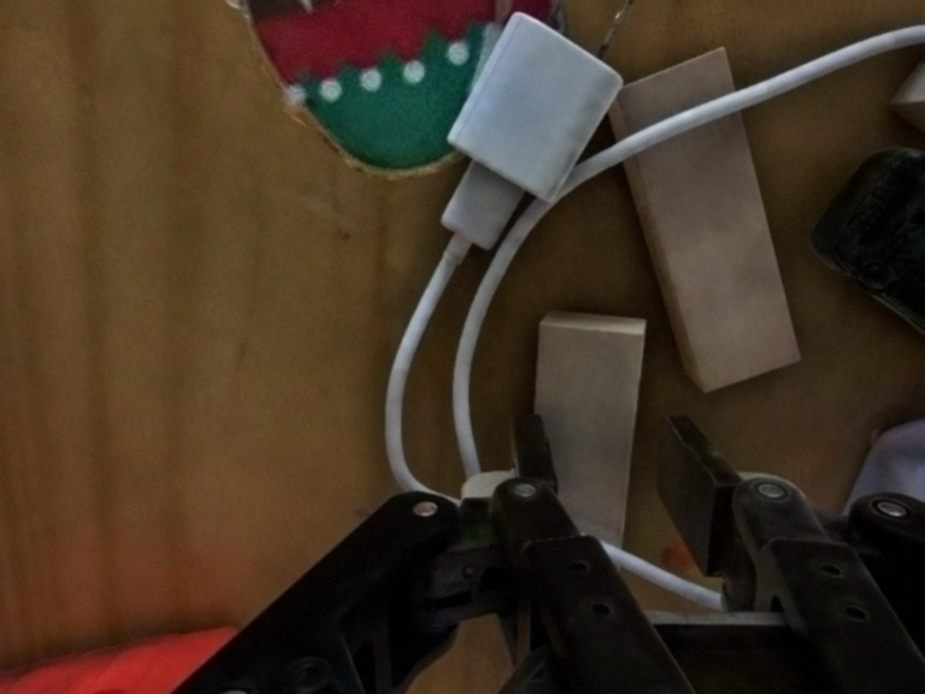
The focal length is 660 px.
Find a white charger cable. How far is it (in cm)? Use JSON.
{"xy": [654, 135], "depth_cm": 13.7}
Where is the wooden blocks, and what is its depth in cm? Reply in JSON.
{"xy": [723, 239], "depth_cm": 15.1}
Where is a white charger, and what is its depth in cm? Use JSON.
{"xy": [506, 115], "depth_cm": 13.1}
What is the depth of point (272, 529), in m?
0.190
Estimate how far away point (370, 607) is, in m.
0.094
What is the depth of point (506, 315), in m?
0.171
